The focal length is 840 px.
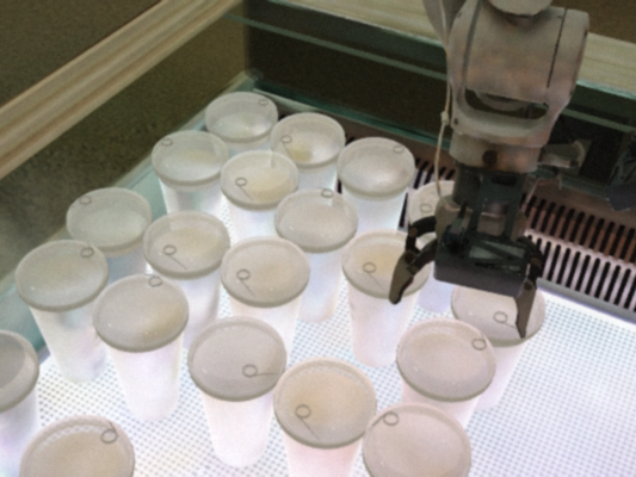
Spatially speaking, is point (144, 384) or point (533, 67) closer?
point (533, 67)

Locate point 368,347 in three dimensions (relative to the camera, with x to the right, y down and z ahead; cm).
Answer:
(5.5, 12.1, 93.0)

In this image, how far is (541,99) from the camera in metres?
0.68

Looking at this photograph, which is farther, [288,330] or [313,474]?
[288,330]

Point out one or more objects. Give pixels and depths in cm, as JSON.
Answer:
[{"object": "white cup", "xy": [240, 352], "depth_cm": 76.6}]

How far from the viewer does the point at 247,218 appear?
96.6 centimetres

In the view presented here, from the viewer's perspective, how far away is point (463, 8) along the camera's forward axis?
0.68 meters

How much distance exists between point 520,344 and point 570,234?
23.0 centimetres

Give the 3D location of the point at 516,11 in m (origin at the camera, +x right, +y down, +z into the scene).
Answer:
(0.151, -0.173, 0.642)

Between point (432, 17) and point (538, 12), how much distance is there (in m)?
0.13

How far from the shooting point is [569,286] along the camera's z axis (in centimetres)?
104.6

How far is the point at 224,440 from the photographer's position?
817mm

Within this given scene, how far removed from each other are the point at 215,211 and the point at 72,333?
251 millimetres

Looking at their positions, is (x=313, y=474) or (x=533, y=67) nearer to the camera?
(x=533, y=67)

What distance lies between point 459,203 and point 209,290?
0.31 metres

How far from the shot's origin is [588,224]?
996 mm

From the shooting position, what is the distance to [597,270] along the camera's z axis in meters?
1.01

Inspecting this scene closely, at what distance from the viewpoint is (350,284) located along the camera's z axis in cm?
87.7
